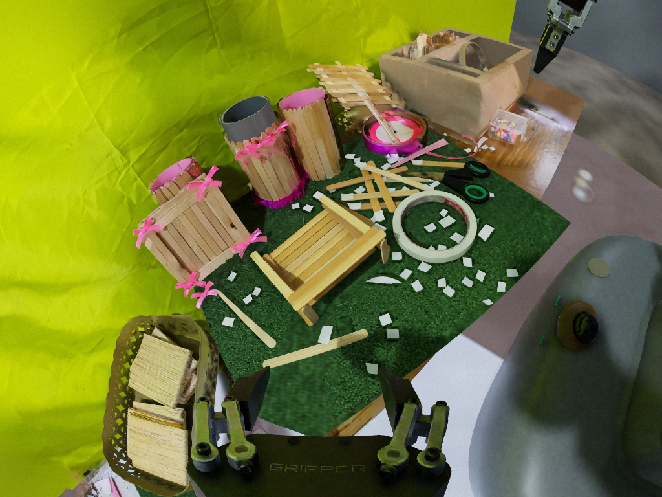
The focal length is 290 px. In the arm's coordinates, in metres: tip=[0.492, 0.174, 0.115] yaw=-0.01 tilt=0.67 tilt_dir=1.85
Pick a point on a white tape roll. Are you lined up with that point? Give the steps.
White tape roll: pixel (461, 249)
Going straight down, the gripper lands at: (342, 381)
Offset right in the image ≈ 0.132 m
Offset up in the image ≈ 0.118 m
Image right, in the arm's axes = (cos(yaw), sin(yaw)) = (cos(-0.01), sin(-0.01)) = (1.000, -0.010)
Image up, in the arm's axes = (-sin(yaw), cos(yaw)) = (0.010, 1.000)
Move = offset right * image right + offset up * image up = 0.132 * (1.000, -0.010) + 0.118 * (0.010, 1.000) = (0.133, 0.117) m
Goal = tip + move = (0.492, 0.174) + (0.133, 0.117) = (0.625, 0.291) m
Length of the move = sqrt(0.133^2 + 0.117^2) = 0.177 m
Lined up (within 0.02 m)? 0.177 >= 0.02, so no
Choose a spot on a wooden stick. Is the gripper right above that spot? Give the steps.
Wooden stick: pixel (344, 338)
Going straight down, the gripper lands at: (342, 381)
Offset right in the image ≈ 0.004 m
Offset up in the image ≈ 0.041 m
Image right, in the arm's axes = (cos(yaw), sin(yaw)) = (cos(-0.01), sin(-0.01)) = (1.000, -0.010)
Image up, in the arm's axes = (-sin(yaw), cos(yaw)) = (0.010, 1.000)
Move = offset right * image right + offset up * image up = 0.004 * (1.000, -0.010) + 0.041 * (0.010, 1.000) = (0.004, 0.041) m
Goal = tip + move = (0.492, 0.174) + (0.004, 0.041) = (0.496, 0.215) m
Length of the move = sqrt(0.004^2 + 0.041^2) = 0.041 m
Lined up (within 0.02 m)? 0.041 >= 0.02, so no
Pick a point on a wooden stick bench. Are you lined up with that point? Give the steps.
Wooden stick bench: pixel (315, 243)
Going straight down, the gripper lands at: (342, 381)
Offset right in the image ≈ -0.028 m
Offset up in the image ≈ 0.155 m
Image right, in the arm's axes = (cos(yaw), sin(yaw)) = (cos(-0.01), sin(-0.01)) = (1.000, -0.010)
Image up, in the arm's axes = (-sin(yaw), cos(yaw)) = (0.010, 1.000)
Move = offset right * image right + offset up * image up = -0.028 * (1.000, -0.010) + 0.155 * (0.010, 1.000) = (-0.026, 0.155) m
Goal = tip + move = (0.492, 0.174) + (-0.026, 0.155) = (0.466, 0.329) m
Length of the move = sqrt((-0.026)^2 + 0.155^2) = 0.157 m
Lined up (within 0.02 m)? 0.157 >= 0.02, so no
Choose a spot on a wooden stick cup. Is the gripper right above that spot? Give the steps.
Wooden stick cup: pixel (272, 160)
Going straight down, the gripper lands at: (342, 381)
Offset right in the image ≈ -0.064 m
Offset up in the image ≈ 0.234 m
Image right, in the arm's axes = (cos(yaw), sin(yaw)) = (cos(-0.01), sin(-0.01)) = (1.000, -0.010)
Image up, in the arm's axes = (-sin(yaw), cos(yaw)) = (0.010, 1.000)
Move = offset right * image right + offset up * image up = -0.064 * (1.000, -0.010) + 0.234 * (0.010, 1.000) = (-0.062, 0.235) m
Goal = tip + move = (0.492, 0.174) + (-0.062, 0.235) = (0.430, 0.409) m
Length of the move = sqrt((-0.062)^2 + 0.235^2) = 0.243 m
Lined up (within 0.02 m)? 0.243 >= 0.02, so no
